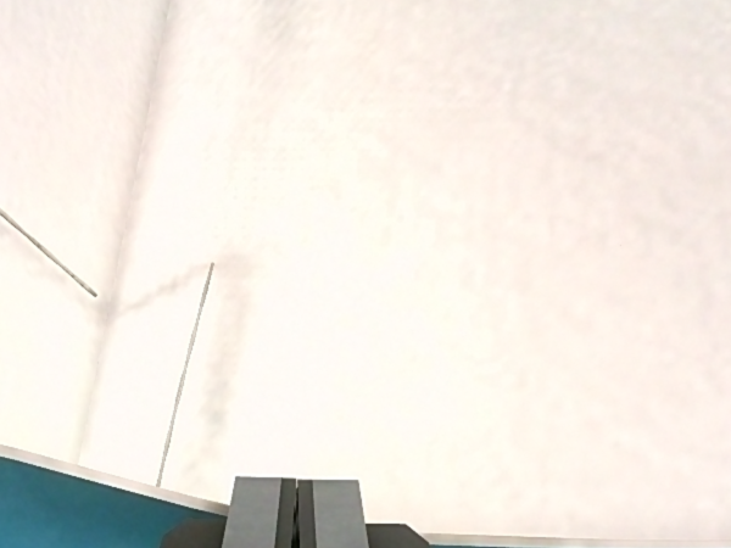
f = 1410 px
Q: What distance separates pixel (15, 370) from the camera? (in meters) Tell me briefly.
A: The distance from the camera to pixel (15, 370) is 0.252 m.
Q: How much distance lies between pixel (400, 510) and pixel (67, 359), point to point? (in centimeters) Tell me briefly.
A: Pixel (400, 510) and pixel (67, 359) sit about 7.6 cm from each other.
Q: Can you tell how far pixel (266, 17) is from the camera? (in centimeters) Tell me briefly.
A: The distance between the lens and pixel (266, 17) is 31.6 cm.
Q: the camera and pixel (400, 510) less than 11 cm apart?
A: no
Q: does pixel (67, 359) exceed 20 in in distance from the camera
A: no
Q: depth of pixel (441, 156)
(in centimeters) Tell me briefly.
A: Pixel (441, 156) is at a depth of 26.6 cm.
